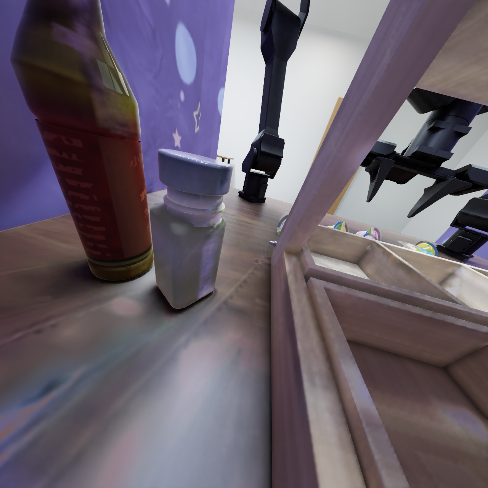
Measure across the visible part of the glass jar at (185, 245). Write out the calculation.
Actual size ≈ 4.9 cm
Endpoints: (152, 248), (222, 243)
Size in the image = √((222 - 152)² + (248 - 243)²) = 70 px
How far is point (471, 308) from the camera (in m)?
0.122
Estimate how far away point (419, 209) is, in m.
0.278
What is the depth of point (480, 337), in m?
0.105
